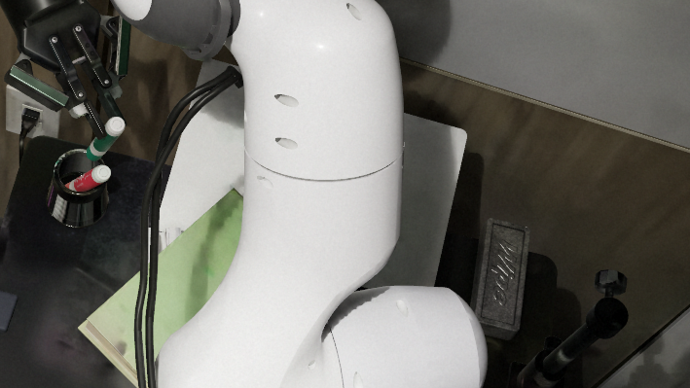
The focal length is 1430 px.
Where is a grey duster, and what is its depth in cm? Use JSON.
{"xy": [494, 256], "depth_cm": 154.6}
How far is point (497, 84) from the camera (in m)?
1.77
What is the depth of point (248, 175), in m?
0.97
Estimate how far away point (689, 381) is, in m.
2.42
